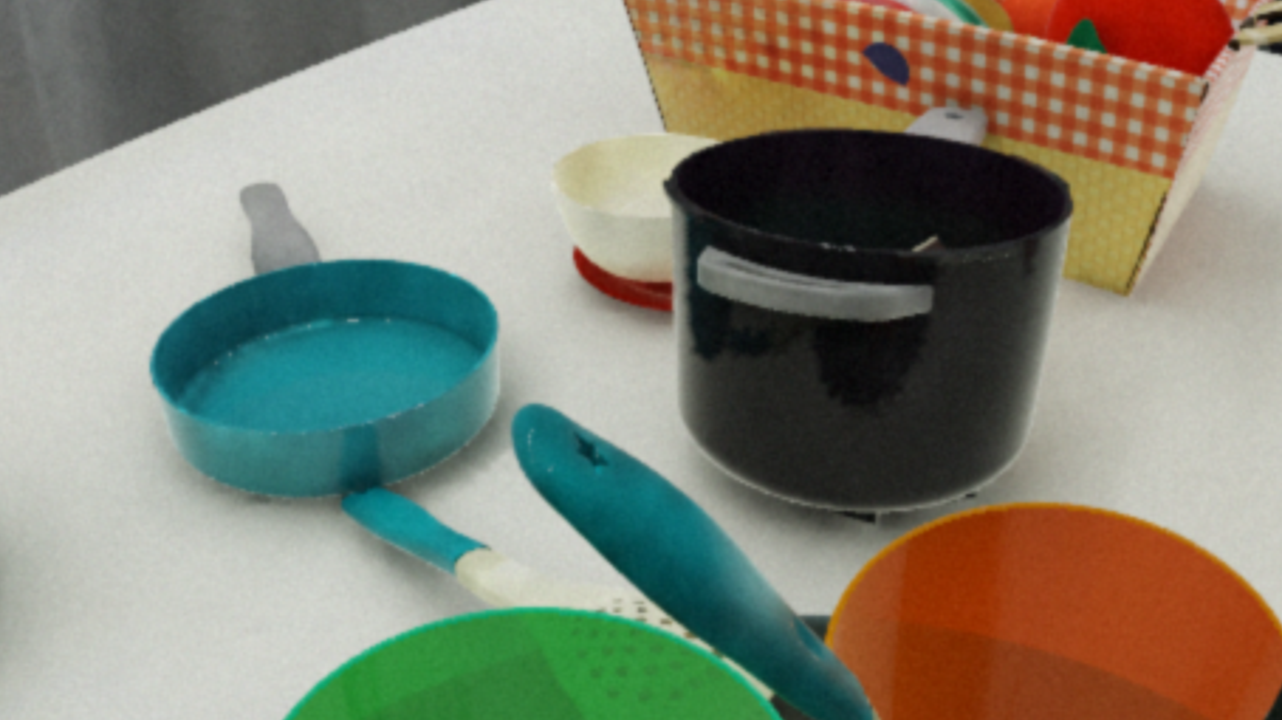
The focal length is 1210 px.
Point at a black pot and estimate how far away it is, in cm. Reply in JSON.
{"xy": [842, 371], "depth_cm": 29.1}
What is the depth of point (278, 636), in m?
0.300
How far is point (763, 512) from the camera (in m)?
0.335
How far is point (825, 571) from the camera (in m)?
0.310
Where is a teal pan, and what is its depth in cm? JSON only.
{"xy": [374, 371], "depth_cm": 40.9}
